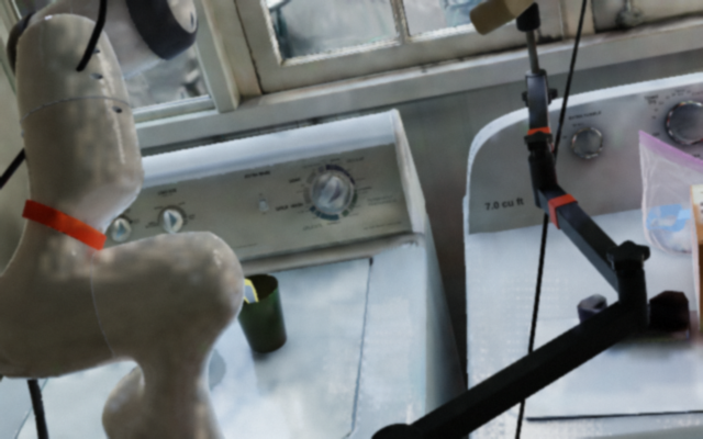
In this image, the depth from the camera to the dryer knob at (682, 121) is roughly 1.5 m.
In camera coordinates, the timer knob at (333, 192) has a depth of 1.6 m.
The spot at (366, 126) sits 1.6 m from the camera.
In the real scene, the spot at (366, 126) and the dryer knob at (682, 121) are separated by 0.5 m, point to point.
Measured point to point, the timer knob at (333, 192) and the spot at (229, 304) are 0.7 m apart.
